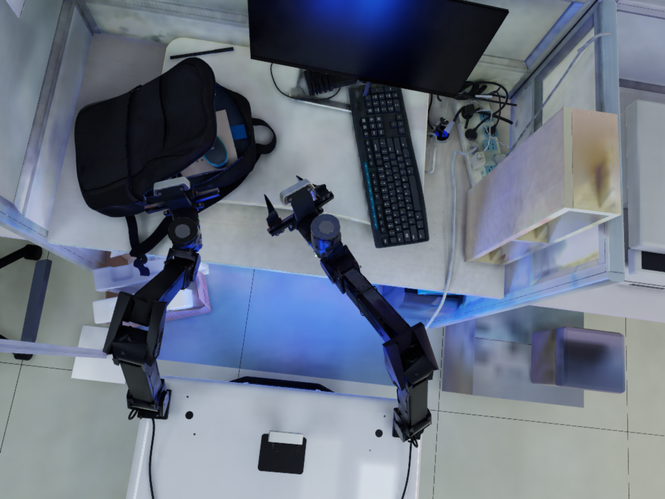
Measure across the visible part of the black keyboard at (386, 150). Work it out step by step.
Real size ≈ 44.8 cm
Edge pixels: (375, 83), (403, 244)
Size in the image = √((403 − 375)² + (244 − 83)²) = 163 px
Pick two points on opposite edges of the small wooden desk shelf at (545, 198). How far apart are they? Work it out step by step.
Real size ≈ 22.8 cm
Edge pixels: (521, 143), (563, 239)
Size in the image = √((563 − 521)² + (239 − 143)²) = 105 px
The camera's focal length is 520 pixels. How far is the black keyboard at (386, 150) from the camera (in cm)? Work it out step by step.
Depth = focal length × real size / size in the image = 520 × 44.8 / 163 = 142.9 cm
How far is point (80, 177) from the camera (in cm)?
129.1
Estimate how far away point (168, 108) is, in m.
1.25
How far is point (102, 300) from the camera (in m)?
1.55
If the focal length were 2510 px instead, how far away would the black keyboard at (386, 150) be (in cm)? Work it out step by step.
Depth = focal length × real size / size in the image = 2510 × 44.8 / 163 = 689.9 cm
